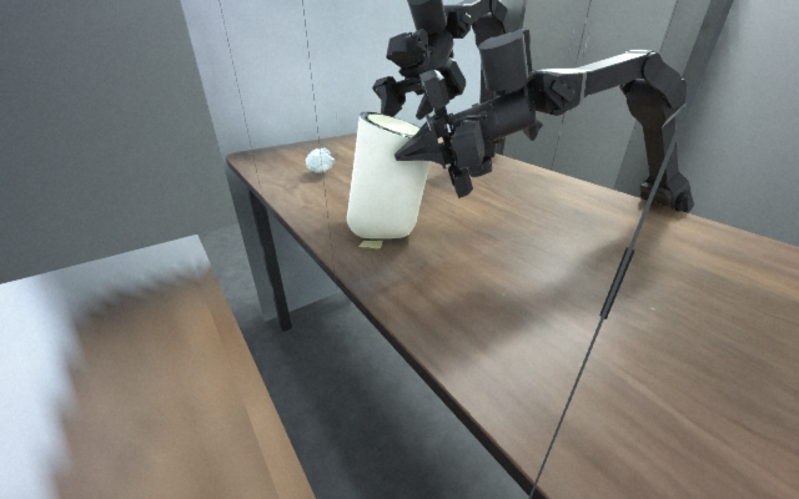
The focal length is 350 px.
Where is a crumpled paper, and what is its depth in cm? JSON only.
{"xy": [326, 157], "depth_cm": 92.3}
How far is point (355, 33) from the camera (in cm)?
121.3
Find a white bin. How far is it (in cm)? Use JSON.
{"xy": [391, 192], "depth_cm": 60.0}
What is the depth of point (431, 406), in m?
1.189
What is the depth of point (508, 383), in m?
0.392
